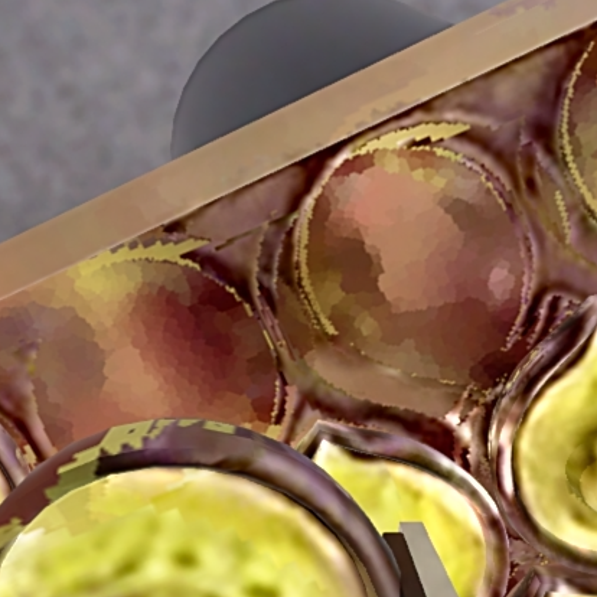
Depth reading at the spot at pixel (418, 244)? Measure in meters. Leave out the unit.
0.220
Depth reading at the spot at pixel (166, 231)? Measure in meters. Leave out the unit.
0.210
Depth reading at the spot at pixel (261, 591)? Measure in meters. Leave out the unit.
0.131
